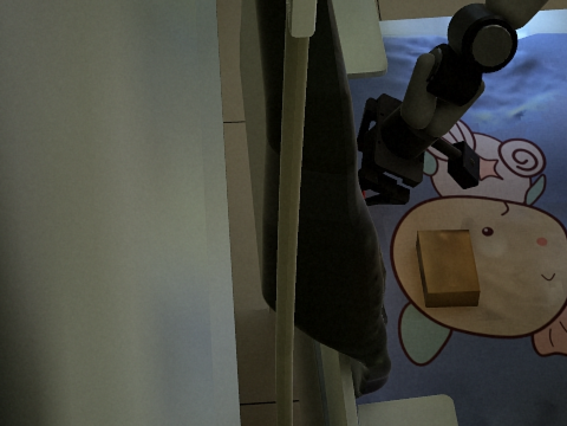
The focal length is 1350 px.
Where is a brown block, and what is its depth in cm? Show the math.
Pixel: (441, 275)
Edges: (442, 229), (454, 306)
Apparent size = sqrt((454 - 442)**2 + (306 - 229)**2) = 78 px
Physical size ~ 9.3 cm
Distance = focal length * physical size / apparent size = 1350 * 9.3 / 78 = 161.0 cm
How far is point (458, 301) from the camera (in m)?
1.573
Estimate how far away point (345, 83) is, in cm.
110.3
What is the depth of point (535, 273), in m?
1.619
